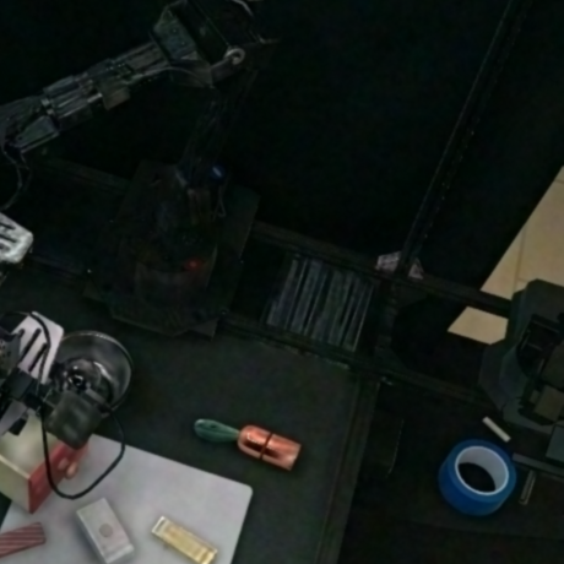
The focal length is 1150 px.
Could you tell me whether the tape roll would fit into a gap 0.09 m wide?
No
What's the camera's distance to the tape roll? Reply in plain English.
It's 1.69 m away.
